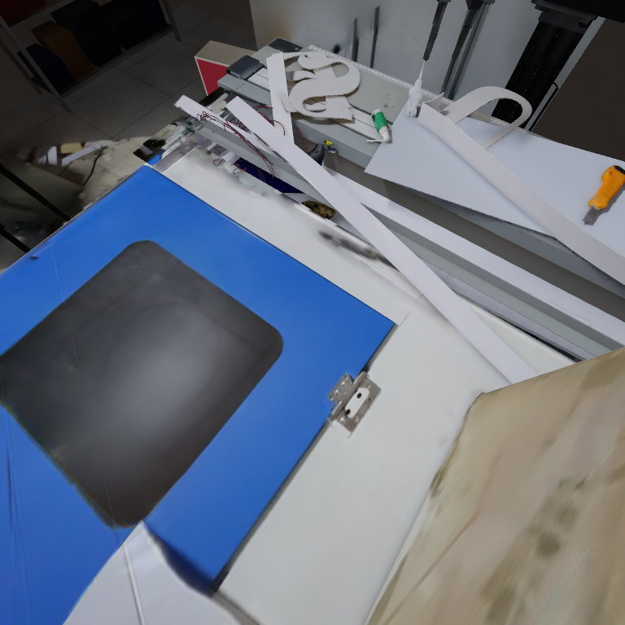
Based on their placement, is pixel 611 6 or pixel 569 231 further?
pixel 611 6

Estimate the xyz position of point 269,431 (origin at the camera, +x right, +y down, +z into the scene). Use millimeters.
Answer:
(-81, 225, 584)

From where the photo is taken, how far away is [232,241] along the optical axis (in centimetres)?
76.3

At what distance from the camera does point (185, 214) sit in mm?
802

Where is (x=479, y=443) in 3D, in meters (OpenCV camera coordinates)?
(0.253, 0.199, 0.468)

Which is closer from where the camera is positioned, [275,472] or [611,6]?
[275,472]

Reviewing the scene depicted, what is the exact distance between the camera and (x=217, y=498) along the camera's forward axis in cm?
54.2

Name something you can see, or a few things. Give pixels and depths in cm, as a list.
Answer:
- white sheet (423,166): 76.9 cm
- orange utility knife (618,180): 70.9 cm
- long white strip (353,214): 69.6 cm

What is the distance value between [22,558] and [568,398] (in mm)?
846

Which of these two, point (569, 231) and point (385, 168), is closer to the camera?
point (569, 231)

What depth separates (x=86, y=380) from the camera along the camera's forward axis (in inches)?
24.92

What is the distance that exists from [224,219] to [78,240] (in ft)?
1.21

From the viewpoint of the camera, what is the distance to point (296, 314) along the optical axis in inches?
26.73

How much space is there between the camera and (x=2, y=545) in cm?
52.3

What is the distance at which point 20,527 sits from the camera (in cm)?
53.3

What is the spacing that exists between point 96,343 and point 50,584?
1.345 feet

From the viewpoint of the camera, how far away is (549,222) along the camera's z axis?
0.67 metres

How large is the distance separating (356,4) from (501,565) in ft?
7.12
